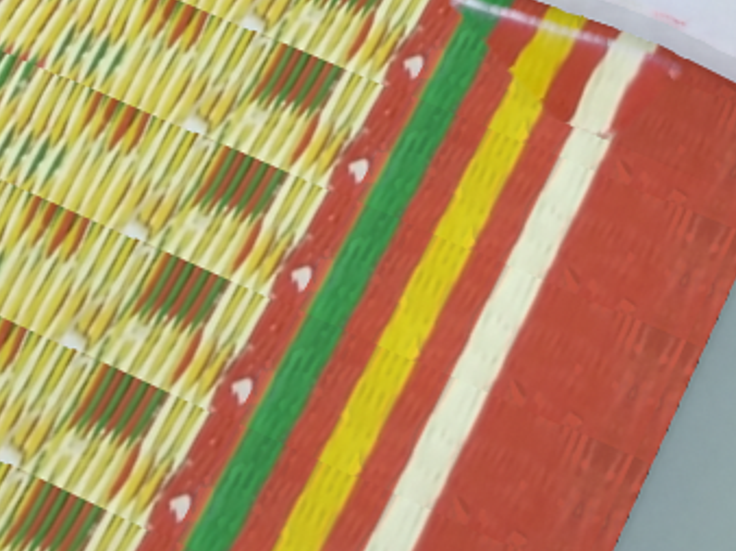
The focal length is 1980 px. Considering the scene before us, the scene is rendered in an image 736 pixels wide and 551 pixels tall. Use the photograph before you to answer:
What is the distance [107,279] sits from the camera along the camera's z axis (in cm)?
60.6

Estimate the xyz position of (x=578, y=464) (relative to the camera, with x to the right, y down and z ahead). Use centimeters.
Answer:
(6.1, 5.5, 57.3)

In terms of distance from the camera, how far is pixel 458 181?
1.980 ft

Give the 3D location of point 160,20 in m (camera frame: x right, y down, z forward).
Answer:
(-0.065, -0.081, 0.631)

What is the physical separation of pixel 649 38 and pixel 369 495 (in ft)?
0.542

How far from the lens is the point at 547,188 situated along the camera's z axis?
0.600 m

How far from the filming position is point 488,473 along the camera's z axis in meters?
0.575

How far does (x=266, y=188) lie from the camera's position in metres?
0.610

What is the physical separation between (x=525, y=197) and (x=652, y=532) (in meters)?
0.108

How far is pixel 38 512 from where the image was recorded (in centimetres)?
58.7

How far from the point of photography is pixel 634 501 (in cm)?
56.8

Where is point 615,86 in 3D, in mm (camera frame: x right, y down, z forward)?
(76, -58, 608)

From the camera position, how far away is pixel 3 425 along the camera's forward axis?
1.955 feet

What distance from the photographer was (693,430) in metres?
0.574
